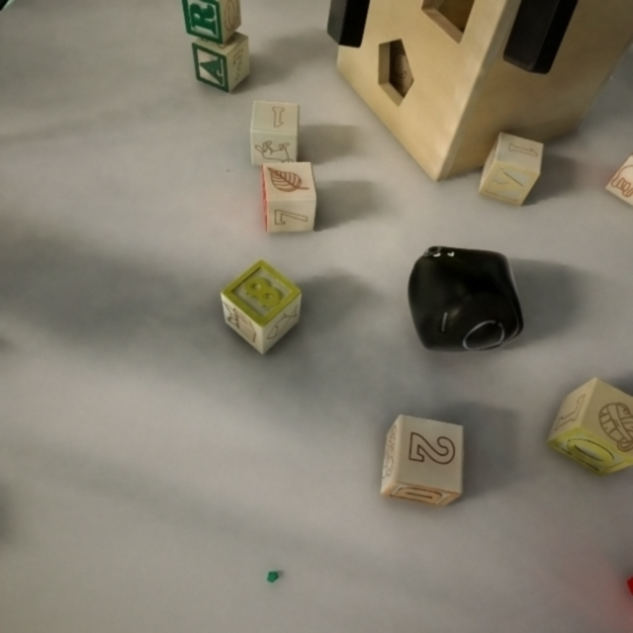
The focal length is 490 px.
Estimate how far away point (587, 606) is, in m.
0.217
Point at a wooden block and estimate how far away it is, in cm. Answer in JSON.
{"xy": [412, 461], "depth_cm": 21.3}
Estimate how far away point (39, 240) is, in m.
0.293
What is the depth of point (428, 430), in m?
0.220
